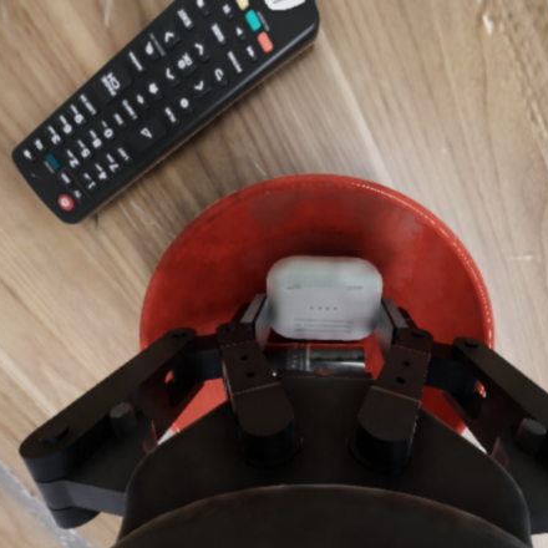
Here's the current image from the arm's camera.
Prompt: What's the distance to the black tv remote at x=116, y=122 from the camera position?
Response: Around 14.0 cm

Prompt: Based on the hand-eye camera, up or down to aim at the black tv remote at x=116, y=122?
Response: Up

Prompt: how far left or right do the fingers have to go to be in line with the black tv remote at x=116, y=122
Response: 10.3 cm left

